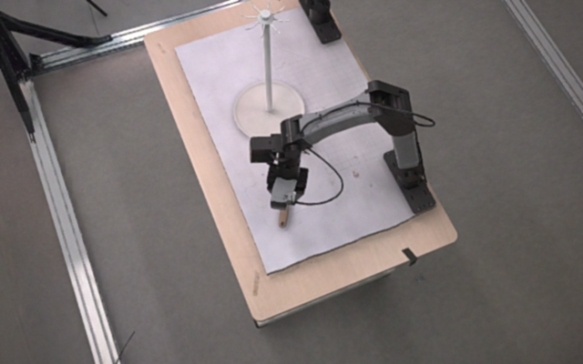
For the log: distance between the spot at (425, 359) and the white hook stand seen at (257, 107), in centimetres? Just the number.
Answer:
106
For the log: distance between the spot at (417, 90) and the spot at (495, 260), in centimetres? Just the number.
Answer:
78
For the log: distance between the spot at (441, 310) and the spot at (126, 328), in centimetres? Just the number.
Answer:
112
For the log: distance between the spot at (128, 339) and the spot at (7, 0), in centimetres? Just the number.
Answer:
169
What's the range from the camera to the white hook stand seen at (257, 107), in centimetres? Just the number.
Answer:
191
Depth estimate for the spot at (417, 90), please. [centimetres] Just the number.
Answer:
272
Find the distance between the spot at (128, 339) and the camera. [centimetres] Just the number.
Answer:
220
